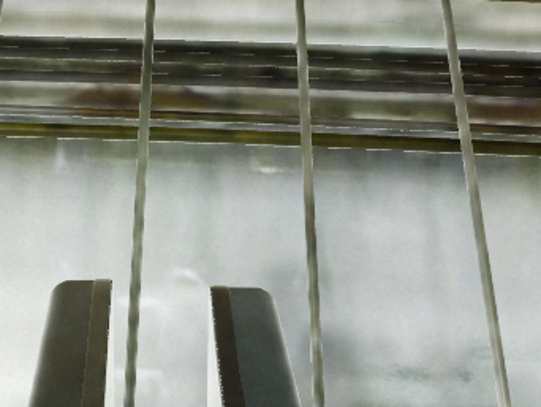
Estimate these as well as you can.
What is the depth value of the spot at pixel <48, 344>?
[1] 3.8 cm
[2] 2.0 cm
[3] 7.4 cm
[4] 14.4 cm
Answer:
[3] 7.4 cm
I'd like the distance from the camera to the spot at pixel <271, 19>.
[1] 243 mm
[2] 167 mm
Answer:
[2] 167 mm
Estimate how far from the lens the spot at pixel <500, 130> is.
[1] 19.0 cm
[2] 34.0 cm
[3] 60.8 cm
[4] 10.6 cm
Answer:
[1] 19.0 cm
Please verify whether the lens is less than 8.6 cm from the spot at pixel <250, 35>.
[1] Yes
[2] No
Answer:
[2] No
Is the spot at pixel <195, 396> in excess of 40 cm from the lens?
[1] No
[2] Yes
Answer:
[1] No
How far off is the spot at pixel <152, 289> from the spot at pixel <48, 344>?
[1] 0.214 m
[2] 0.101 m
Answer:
[2] 0.101 m
